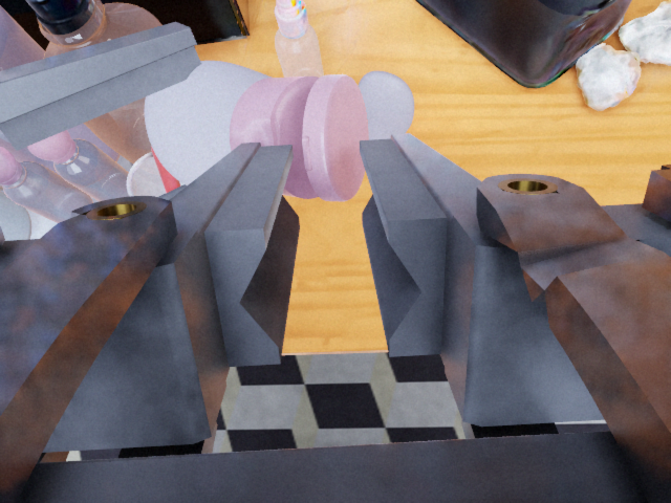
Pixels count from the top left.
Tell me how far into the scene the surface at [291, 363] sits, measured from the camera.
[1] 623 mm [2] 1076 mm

2

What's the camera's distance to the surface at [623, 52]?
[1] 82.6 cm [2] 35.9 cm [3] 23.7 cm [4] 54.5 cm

2

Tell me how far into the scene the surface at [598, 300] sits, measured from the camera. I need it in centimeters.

2.8 cm

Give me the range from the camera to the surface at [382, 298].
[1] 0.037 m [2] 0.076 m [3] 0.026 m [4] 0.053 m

2

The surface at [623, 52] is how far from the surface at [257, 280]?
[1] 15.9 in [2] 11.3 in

1

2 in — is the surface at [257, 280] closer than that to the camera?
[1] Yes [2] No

2

